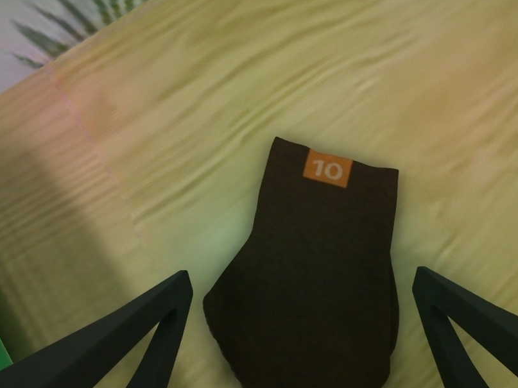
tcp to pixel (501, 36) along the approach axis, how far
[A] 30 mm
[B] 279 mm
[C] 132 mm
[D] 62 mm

C

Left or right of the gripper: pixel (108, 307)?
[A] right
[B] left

B

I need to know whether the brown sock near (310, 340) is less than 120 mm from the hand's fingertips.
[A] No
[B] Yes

B

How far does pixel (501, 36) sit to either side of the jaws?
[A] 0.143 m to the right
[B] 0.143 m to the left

A

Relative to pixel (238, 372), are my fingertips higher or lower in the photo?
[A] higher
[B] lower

A

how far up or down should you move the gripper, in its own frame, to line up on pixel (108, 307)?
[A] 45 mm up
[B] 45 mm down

B

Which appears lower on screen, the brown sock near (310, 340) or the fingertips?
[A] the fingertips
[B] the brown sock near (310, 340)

B

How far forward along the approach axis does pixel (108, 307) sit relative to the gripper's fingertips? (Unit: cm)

2.3 cm

